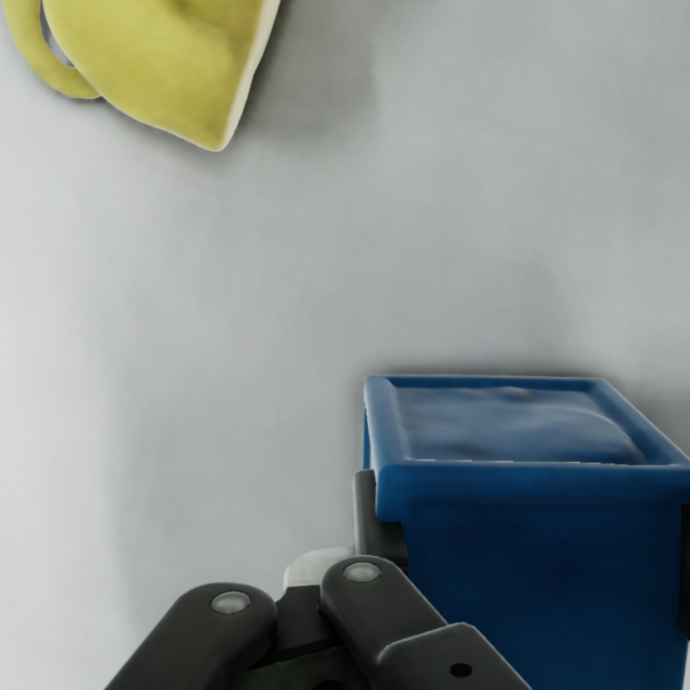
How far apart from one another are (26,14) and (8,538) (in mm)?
118

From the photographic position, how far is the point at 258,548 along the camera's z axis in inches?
7.94

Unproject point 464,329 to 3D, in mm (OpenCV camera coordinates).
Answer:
(27, -4, 190)

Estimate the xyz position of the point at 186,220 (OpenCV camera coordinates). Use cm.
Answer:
(-3.4, -2.7, 18.2)

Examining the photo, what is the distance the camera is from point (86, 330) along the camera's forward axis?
18.7cm

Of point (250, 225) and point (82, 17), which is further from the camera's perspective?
point (250, 225)

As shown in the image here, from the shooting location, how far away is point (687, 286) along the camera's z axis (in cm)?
18.9

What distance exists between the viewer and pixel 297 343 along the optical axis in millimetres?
189

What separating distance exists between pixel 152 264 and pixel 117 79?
0.04 meters

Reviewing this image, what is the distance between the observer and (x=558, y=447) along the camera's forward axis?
150 millimetres

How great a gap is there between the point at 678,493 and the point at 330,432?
0.08 m

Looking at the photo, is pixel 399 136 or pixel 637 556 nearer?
pixel 637 556

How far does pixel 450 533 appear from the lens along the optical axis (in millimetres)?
142

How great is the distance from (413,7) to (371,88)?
0.02 metres

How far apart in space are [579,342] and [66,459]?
12.0 centimetres

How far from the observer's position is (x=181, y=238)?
18.3 centimetres

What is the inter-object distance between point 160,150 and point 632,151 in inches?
3.97

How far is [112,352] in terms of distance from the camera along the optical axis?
189mm

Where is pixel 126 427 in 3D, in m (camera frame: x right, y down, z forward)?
(-0.050, 0.019, 0.193)

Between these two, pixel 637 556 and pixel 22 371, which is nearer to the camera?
pixel 637 556

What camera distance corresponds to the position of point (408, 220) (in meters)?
0.18
